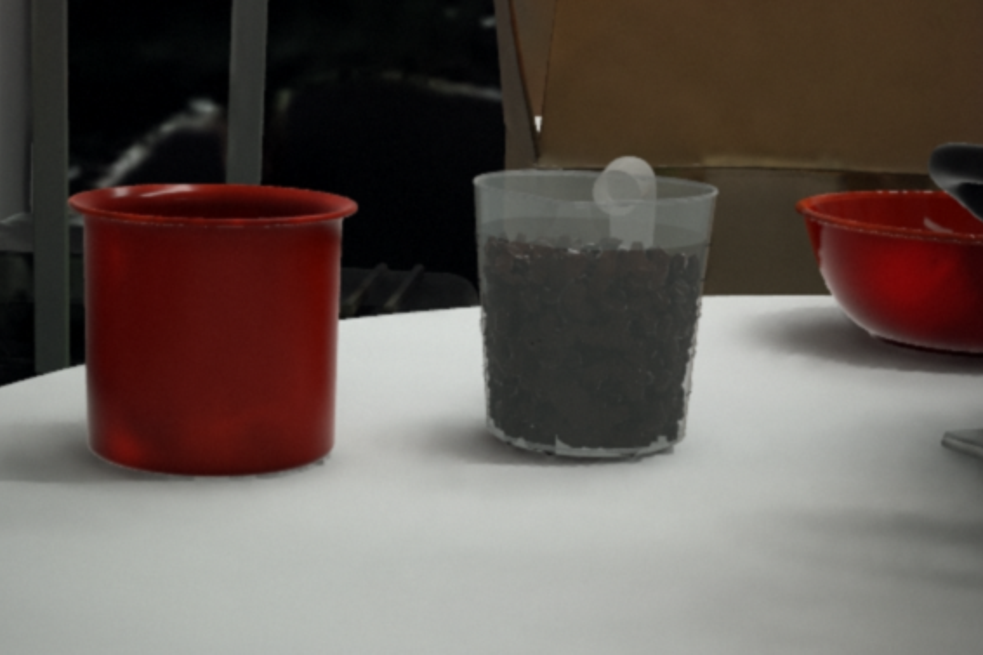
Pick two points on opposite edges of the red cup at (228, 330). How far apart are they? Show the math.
Physical size ≈ 7.8 cm
Endpoints: (85, 330), (338, 330)
Size in pixels = 338 - 85 = 253 px
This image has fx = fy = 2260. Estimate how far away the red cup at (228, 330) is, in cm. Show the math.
Depth = focal length × physical size / size in pixels = 2260 × 7.8 / 253 = 69.7 cm
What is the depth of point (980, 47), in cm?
127.6
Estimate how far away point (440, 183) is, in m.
2.126
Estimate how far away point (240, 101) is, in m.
1.488
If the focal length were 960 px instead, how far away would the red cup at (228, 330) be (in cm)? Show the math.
Depth = focal length × physical size / size in pixels = 960 × 7.8 / 253 = 29.6 cm
